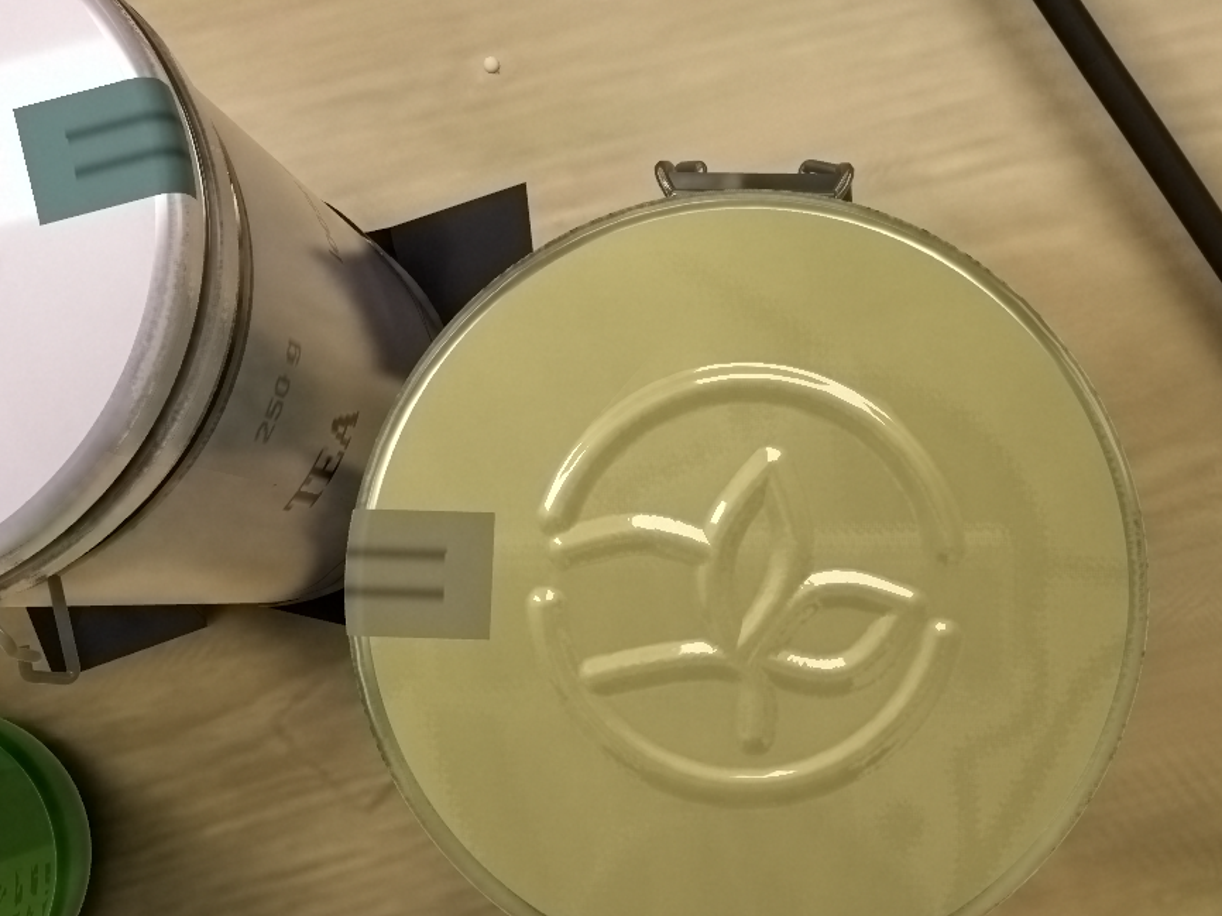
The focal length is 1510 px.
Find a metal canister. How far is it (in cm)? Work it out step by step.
Pixel: (821, 641)
Edge pixels: (459, 872), (1035, 310)
Size in pixels = sqrt((1035 - 459)**2 + (872 - 310)**2) = 805 px
True size ~ 9.0 cm
Depth = focal length * true size / size in pixels = 1510 * 9.0 / 805 = 16.9 cm
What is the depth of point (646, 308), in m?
0.17
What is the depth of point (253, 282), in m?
0.21
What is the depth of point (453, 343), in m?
0.17
